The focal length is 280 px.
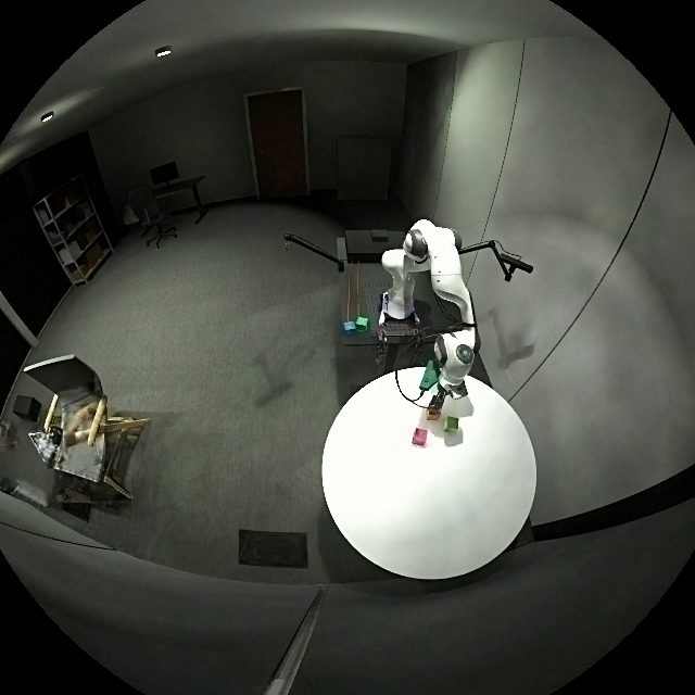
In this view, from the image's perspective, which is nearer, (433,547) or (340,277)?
(433,547)

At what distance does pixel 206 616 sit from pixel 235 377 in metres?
1.862

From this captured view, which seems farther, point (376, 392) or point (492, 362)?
point (492, 362)

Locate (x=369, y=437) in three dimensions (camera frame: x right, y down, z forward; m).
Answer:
(0.095, 0.384, 1.144)

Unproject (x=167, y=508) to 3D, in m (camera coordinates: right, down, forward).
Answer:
(-1.293, 1.160, 1.461)

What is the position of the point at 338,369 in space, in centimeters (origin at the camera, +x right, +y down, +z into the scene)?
(-7.6, 18.2, 226.3)

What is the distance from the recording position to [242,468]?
5.639 ft

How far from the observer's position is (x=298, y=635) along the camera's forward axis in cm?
50.0

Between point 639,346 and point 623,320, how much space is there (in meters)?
0.149

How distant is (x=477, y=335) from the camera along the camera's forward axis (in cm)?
93.6

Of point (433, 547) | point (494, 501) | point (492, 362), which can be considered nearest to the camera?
point (433, 547)

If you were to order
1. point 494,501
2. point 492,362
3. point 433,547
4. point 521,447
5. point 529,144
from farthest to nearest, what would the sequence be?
point 492,362 > point 529,144 > point 521,447 > point 494,501 > point 433,547

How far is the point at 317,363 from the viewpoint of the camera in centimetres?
230.1

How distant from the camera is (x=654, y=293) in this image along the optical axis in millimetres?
627

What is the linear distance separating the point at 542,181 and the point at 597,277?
73.4cm

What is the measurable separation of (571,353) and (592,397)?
29.0cm

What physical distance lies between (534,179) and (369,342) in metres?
1.547

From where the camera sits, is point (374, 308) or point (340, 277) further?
point (340, 277)

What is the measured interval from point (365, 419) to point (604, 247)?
1474 mm

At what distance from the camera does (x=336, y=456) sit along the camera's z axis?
1.087 meters

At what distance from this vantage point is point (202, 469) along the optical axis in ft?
5.527

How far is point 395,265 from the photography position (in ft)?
4.041

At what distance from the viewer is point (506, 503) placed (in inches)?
36.33
